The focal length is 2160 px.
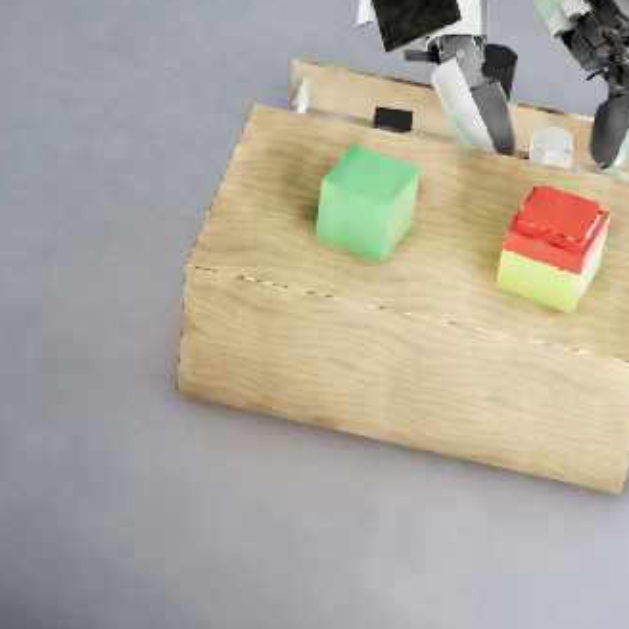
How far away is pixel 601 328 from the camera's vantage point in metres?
0.838

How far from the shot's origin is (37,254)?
0.948 m

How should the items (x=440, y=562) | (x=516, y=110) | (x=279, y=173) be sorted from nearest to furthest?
(x=440, y=562) → (x=279, y=173) → (x=516, y=110)

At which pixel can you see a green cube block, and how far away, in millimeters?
(378, 186), 843 millimeters

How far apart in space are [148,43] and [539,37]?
20.1 cm

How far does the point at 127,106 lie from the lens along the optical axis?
3.392 ft

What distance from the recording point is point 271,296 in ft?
2.770

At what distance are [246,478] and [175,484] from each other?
28mm

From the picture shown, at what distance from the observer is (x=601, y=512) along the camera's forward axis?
864 millimetres

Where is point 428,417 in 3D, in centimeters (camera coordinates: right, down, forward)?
(4.5, 4.1, 86.7)

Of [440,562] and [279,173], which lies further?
[279,173]

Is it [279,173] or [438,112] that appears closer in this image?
[279,173]

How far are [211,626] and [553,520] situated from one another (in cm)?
14.7

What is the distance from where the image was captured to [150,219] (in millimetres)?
972

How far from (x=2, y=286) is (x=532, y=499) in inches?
9.64

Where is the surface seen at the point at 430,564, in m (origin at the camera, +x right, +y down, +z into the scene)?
(0.044, 0.096, 0.835)

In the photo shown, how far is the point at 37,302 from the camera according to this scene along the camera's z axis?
3.033 feet

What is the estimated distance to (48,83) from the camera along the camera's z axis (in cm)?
104.2
